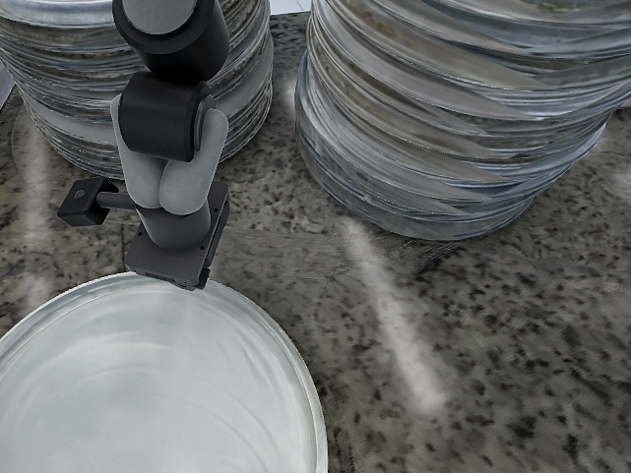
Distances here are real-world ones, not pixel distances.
> From pixel <12, 29>, how far is pixel <199, 431>? Round it.
45 centimeters
> Could you check if pixel <494, 57> is closer to the camera than 10 centimeters? Answer yes or no.
no
> Is pixel <83, 296> nearer than 30 centimeters to the camera or not? Answer yes or no.
no
> How far is pixel <199, 431> from where the picture was taken? Round it.
39 centimeters
> Along the viewing direction, how far away is pixel <314, 106>? Round it.
51 centimeters
> How far apart, point to point, are pixel <494, 57> and pixel <83, 296>? Round it.
45 centimeters
> If I'm looking through this camera, how far away is pixel <291, 450>? Round it.
40 centimeters
> Camera-to-pixel <12, 29> range? Round it.
39 centimeters
